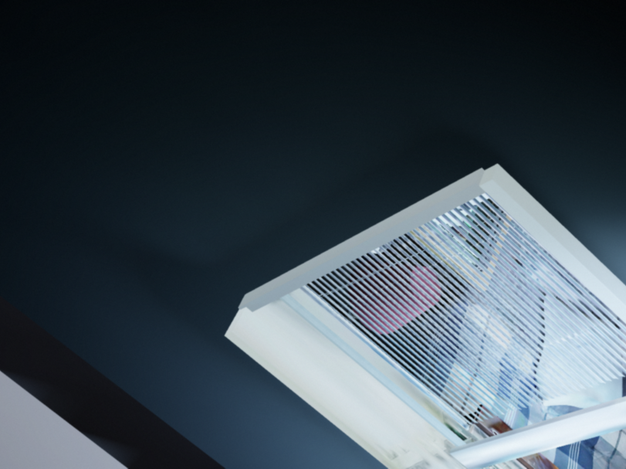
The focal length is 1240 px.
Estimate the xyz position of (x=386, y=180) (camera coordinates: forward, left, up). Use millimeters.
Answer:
(2813, -168, 122)

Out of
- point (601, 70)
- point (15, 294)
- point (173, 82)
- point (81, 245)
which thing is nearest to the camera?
point (601, 70)

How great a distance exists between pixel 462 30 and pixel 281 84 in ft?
1.530

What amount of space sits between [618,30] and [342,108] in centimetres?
65.2

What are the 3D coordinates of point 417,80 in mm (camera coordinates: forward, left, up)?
(2559, -216, 319)

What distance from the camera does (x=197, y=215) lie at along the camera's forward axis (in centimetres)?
316.2

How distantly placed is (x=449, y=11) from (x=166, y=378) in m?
1.813

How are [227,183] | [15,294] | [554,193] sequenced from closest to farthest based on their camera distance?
[554,193], [227,183], [15,294]

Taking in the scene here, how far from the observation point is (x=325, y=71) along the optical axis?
2.635m

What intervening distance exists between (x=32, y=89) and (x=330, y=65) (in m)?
0.834

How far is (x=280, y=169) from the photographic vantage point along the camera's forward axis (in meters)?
2.917

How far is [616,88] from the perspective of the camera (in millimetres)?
2390

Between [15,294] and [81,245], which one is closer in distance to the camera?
[81,245]

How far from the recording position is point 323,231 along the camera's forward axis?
3027 mm

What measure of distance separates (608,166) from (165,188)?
3.738ft

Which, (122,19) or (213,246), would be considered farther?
(213,246)

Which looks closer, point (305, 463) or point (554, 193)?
point (554, 193)

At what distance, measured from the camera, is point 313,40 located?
2.584 meters

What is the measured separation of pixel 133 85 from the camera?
9.479ft

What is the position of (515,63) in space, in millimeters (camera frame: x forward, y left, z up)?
(2435, -397, 337)

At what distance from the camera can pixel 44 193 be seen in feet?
10.944

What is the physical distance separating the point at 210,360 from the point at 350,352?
0.481 metres

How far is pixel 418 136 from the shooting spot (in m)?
2.676
